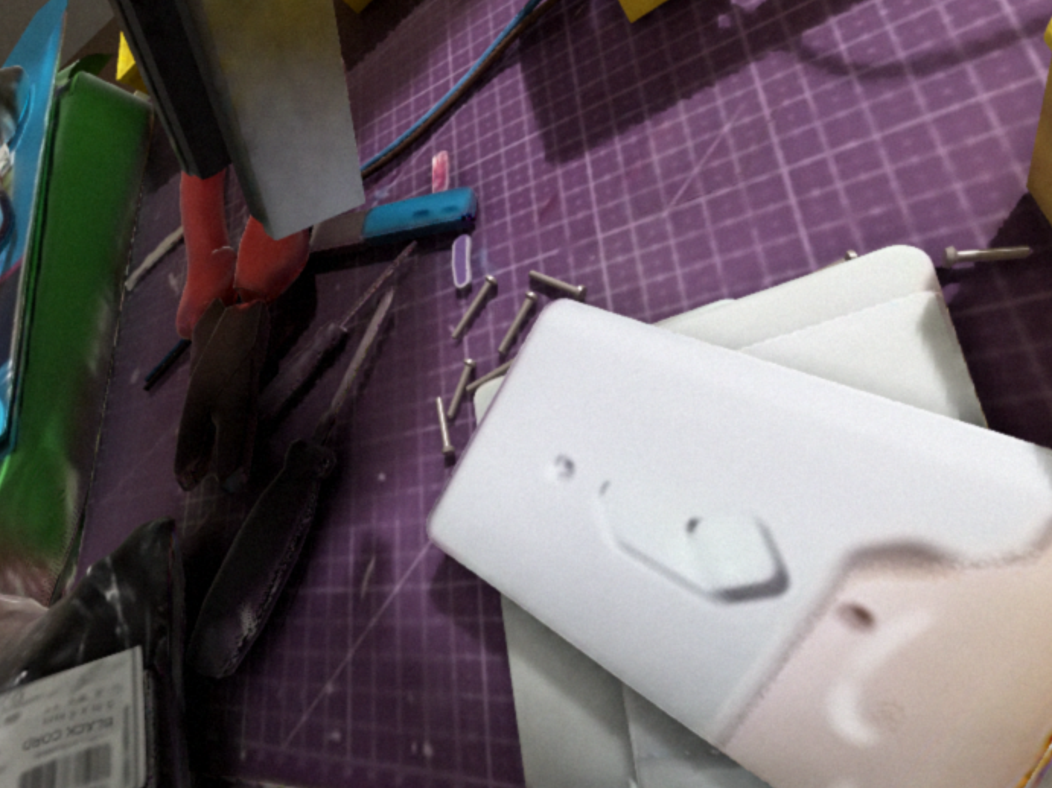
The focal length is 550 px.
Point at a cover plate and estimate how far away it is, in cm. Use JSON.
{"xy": [920, 563], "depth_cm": 9.5}
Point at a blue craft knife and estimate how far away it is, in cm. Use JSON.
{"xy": [357, 235], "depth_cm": 21.9}
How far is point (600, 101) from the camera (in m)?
0.181
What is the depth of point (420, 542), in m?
0.174
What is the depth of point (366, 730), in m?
0.167
